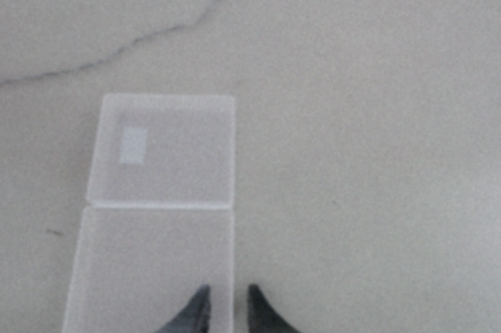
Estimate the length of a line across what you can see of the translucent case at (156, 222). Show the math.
Physical span ≈ 11.1 cm
Edges: (81, 222), (234, 224)
Span in the image = √((234 - 81)² + (224 - 222)²) = 153 px
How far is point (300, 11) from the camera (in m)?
0.250
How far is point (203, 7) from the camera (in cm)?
25.0
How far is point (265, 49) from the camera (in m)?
0.237
